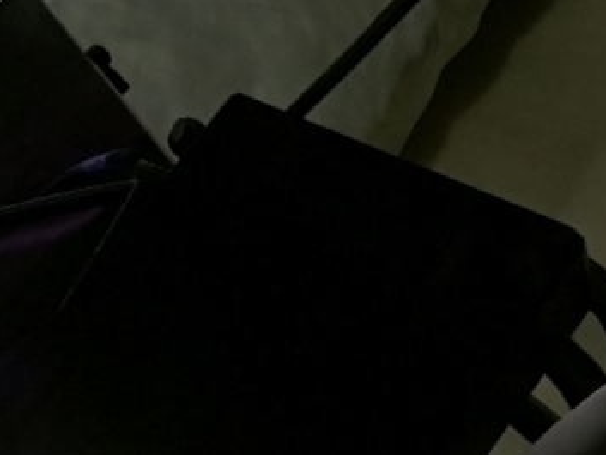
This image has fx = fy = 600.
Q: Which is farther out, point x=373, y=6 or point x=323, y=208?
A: Point x=373, y=6
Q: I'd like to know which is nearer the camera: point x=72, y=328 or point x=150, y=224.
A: Point x=150, y=224
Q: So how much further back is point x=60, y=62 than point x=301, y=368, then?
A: 20.6 centimetres
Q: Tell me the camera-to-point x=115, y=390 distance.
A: 17.4 centimetres
